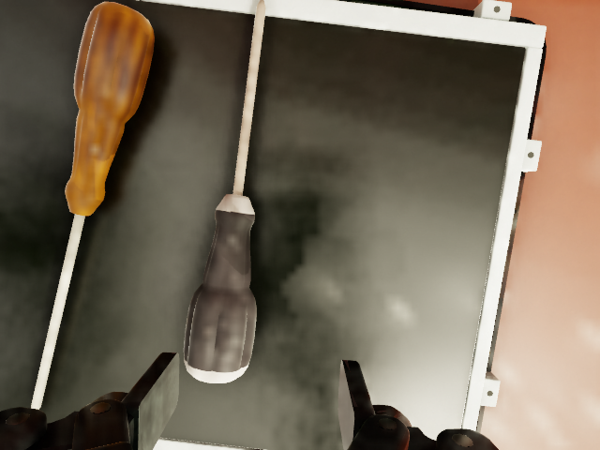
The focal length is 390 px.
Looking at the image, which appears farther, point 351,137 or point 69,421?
point 351,137

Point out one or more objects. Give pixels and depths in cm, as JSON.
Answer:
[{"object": "orange handled screwdriver", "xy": [113, 90], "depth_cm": 18.0}, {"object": "black handled screwdriver", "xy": [217, 304], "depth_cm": 18.4}]

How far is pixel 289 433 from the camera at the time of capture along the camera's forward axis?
0.223m

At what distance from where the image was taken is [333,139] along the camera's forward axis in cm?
20.6

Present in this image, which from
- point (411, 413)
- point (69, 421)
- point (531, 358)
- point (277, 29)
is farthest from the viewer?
point (531, 358)

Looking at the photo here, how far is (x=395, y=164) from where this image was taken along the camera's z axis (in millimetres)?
207

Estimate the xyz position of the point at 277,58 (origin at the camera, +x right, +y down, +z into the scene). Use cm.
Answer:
(-1.2, -8.5, 20.2)

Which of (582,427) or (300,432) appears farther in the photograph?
(582,427)

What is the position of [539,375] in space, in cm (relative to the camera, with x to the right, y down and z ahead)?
(15.9, 10.0, 26.1)

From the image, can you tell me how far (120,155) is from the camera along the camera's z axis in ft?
0.681

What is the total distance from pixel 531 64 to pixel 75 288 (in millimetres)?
267

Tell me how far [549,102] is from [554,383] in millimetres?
182

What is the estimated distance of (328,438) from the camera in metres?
0.223

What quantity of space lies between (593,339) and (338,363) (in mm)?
176

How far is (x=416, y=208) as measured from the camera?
0.209m

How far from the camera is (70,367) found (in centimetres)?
22.0

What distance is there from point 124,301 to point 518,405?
25.9 cm

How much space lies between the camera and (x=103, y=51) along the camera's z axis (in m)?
0.173
